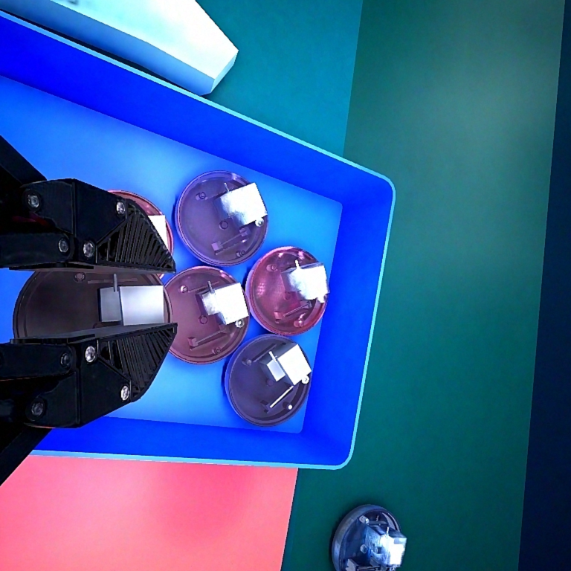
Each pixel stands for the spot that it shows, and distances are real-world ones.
Question: What distance is there between pixel (214, 250) and pixel (279, 56)? Tell me briefly.
Answer: My estimate is 6.6 inches.

Question: Is the purple housing seen at (228, 221) more distant from the camera than 9 inches?
Answer: Yep.

Question: From the camera, how far is pixel (183, 290)? Tell me briefly.
Answer: It's roughly 11.1 inches from the lens.

Question: Work out how far pixel (206, 386) is from the camera's viewpoint. Tell me briefly.
Answer: It's about 12.0 inches away.

Question: Distance of pixel (279, 56) from the lens? Tell me briefly.
Answer: Roughly 13.6 inches from the viewpoint.

Question: In this picture, how far from the camera is pixel (340, 370)? Tell me briefly.
Answer: 12.5 inches or so.

Question: How distant is pixel (246, 442) from the purple housing seen at (228, 221)? Tell me briefly.
Answer: That's roughly 5.9 inches.

